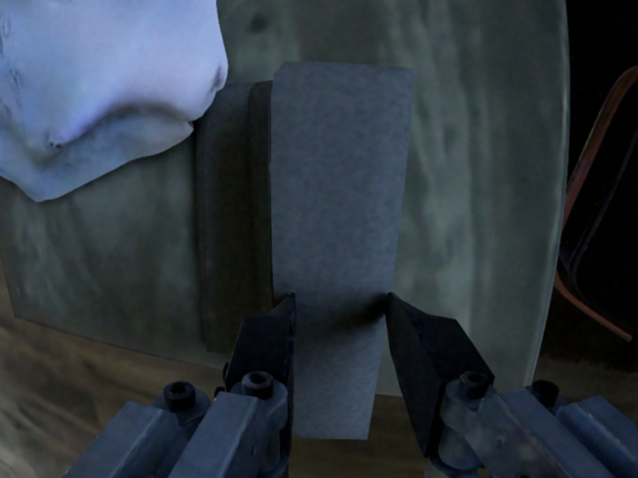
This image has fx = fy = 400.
| deeper object, the dark basket @ (609,228) vs point (114,265) | the dark basket @ (609,228) |
| point (350,89) camera range | 11.0 cm |
| the crumpled white towel @ (87,76) camera distance | 14.7 cm |
